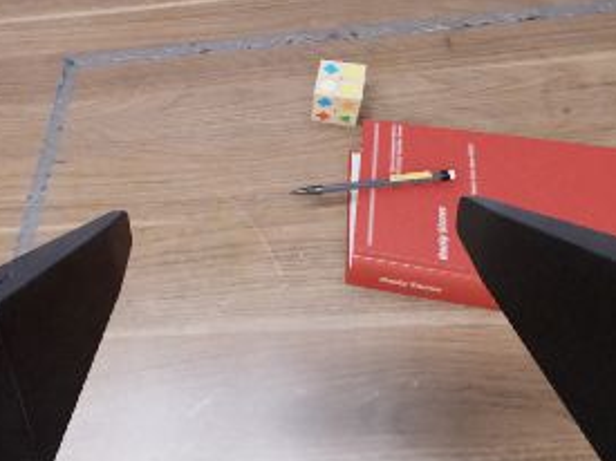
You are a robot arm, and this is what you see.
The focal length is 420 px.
more distant of the spot at pixel column 558, row 278 / the puzzle cube near column 348, row 77	puzzle cube near column 348, row 77
depth of the spot at pixel column 343, row 32 (cm)	52.3
the spot at pixel column 151, row 446 observed depth (cm)	34.9
distance camera to the spot at pixel column 148, row 265 (cm)	39.7
